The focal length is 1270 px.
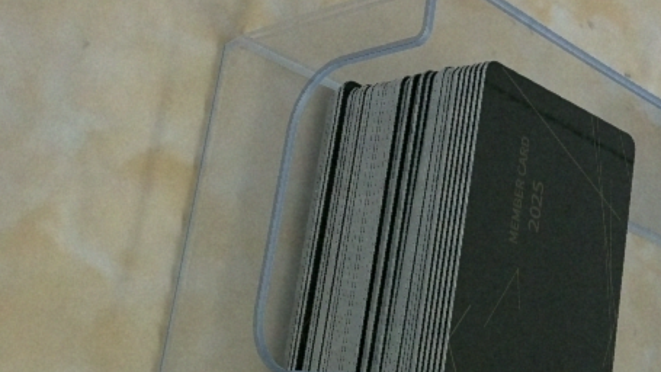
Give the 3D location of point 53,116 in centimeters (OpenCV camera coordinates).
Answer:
(-5.5, -1.4, 25.0)

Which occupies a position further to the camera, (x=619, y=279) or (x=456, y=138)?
(x=619, y=279)

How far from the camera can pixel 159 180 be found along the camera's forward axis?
0.875 feet

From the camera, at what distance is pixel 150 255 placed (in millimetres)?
264

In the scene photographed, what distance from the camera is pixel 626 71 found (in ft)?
1.273

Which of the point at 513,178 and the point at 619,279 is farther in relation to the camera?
the point at 619,279

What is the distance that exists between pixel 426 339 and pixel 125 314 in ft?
0.201

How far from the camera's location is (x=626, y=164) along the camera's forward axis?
29.5 cm

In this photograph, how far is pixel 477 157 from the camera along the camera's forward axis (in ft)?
0.852

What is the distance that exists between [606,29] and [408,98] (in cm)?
12.7

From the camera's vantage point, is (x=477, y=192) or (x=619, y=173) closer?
(x=477, y=192)

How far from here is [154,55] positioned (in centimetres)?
26.9

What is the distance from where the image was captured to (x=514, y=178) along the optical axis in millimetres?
267

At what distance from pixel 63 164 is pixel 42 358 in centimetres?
3.8

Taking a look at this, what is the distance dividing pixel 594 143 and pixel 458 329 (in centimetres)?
6.2

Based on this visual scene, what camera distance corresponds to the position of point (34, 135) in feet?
0.810

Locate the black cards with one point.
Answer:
(315,256)

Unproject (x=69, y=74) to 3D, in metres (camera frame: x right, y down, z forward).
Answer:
(-0.053, -0.022, 0.254)
